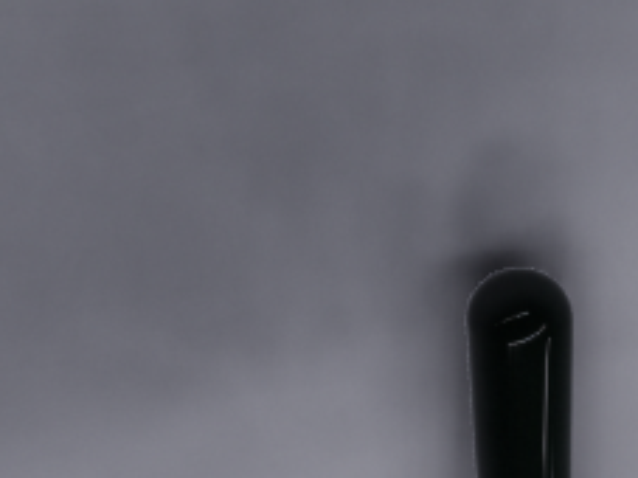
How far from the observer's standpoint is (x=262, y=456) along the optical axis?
16.5 cm

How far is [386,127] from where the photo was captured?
134 mm

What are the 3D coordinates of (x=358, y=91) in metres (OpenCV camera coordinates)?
(0.007, -0.022, 0.132)

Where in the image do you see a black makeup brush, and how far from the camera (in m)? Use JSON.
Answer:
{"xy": [512, 445], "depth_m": 0.135}

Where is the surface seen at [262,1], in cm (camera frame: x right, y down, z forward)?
(-0.7, -3.3, 12.9)

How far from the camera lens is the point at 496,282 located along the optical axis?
132 mm

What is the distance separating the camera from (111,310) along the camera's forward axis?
0.507ft

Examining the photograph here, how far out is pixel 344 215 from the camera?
141 millimetres

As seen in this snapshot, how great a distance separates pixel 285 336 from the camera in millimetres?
153

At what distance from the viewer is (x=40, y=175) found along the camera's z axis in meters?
0.145

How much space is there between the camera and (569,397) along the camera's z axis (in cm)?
13.5
